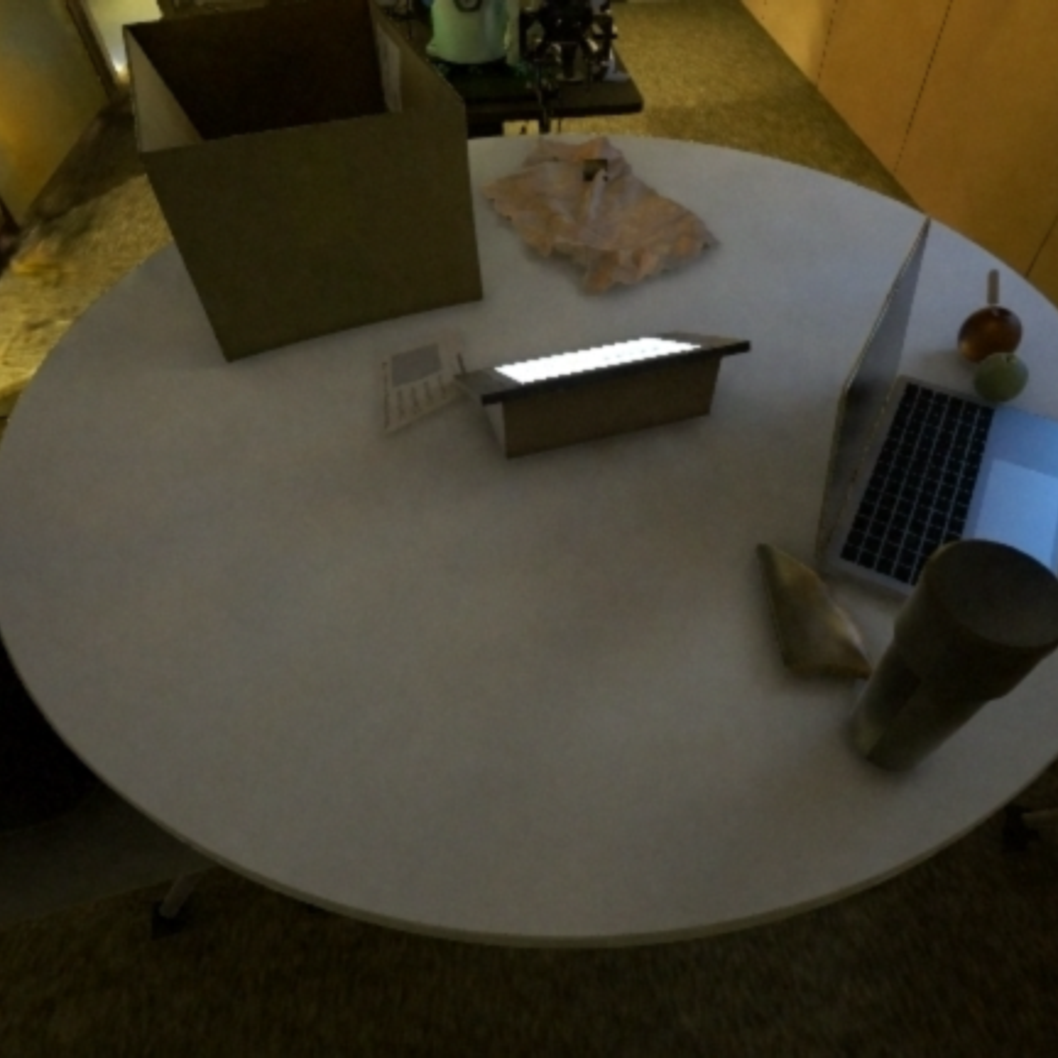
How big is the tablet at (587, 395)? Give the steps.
Physical span ≈ 27.0 cm
Edges: (487, 415), (719, 369)
Span in pixels = √((719 - 487)² + (415 - 369)²) = 237 px
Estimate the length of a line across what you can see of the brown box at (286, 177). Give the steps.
Physical span ≈ 35.0 cm
Edges: (156, 195), (467, 154)
Span in pixels = √((467 - 156)² + (195 - 154)²) = 314 px
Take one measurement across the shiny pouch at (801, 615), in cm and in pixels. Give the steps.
Physical span ≈ 6.7 cm
Edges: (771, 624), (839, 604)
Span in pixels = √((839 - 771)² + (624 - 604)²) = 71 px
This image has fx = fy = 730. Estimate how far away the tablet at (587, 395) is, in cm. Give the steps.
Distance from the camera = focal length × physical span / span in pixels = 730 × 27.0 / 237 = 83.2 cm
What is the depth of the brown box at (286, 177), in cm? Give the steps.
Distance from the camera = focal length × physical span / span in pixels = 730 × 35.0 / 314 = 81.4 cm
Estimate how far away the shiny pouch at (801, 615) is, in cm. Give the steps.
Distance from the camera = focal length × physical span / span in pixels = 730 × 6.7 / 71 = 68.9 cm
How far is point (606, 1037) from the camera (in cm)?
108.0
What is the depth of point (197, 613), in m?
0.706
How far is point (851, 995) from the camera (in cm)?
110.9
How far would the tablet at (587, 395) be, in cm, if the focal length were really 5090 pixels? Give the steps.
Distance from the camera = focal length × physical span / span in pixels = 5090 × 27.0 / 237 = 579.9 cm
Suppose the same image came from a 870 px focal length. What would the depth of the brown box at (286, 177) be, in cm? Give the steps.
Distance from the camera = focal length × physical span / span in pixels = 870 × 35.0 / 314 = 97.0 cm
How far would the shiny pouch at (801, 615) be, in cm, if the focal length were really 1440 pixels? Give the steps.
Distance from the camera = focal length × physical span / span in pixels = 1440 × 6.7 / 71 = 135.9 cm
